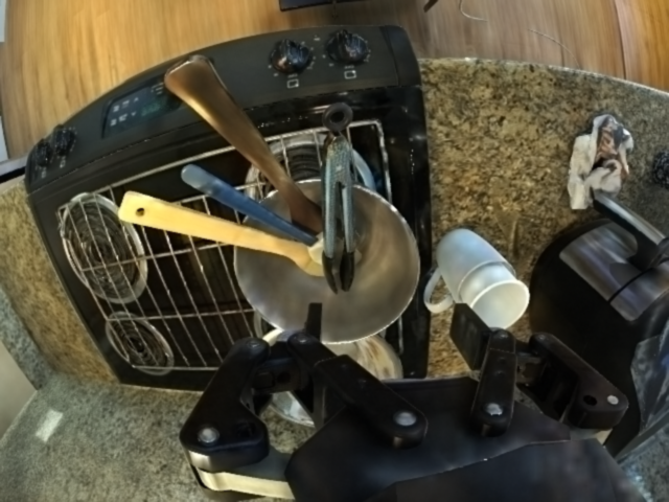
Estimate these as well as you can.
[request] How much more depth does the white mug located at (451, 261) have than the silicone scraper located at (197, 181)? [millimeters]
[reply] 176
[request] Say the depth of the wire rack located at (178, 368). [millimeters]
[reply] 552
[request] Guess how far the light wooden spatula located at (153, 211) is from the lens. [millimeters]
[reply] 220
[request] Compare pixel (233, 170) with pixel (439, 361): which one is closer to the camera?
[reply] pixel (233, 170)
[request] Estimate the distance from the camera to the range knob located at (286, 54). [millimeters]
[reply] 333
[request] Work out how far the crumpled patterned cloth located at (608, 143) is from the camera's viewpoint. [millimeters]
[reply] 322
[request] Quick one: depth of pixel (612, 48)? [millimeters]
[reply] 877
